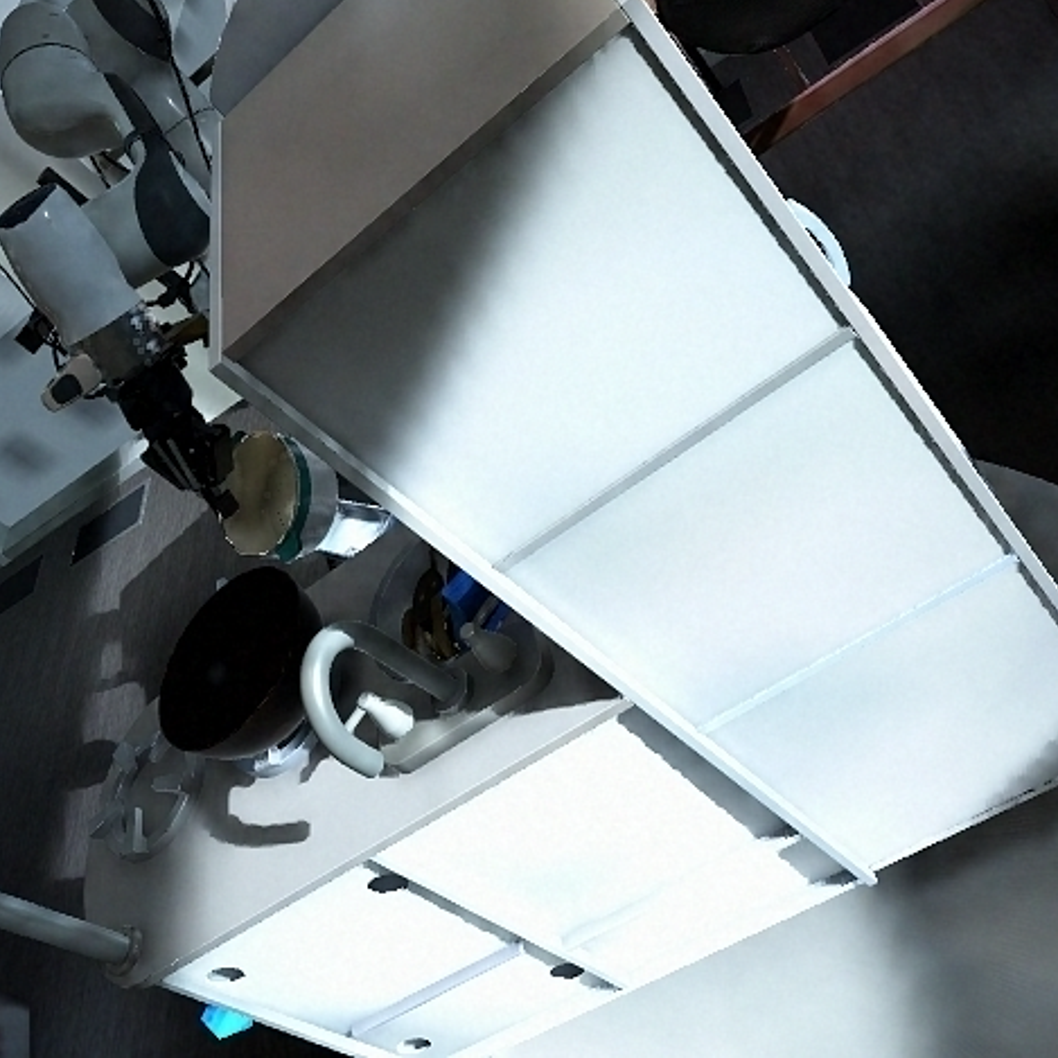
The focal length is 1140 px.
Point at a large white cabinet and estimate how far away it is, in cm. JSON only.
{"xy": [607, 459], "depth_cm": 63.9}
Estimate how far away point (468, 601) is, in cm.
86.1
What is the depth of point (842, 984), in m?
1.01
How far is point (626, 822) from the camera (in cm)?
89.5
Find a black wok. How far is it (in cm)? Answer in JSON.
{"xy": [204, 709], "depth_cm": 101.0}
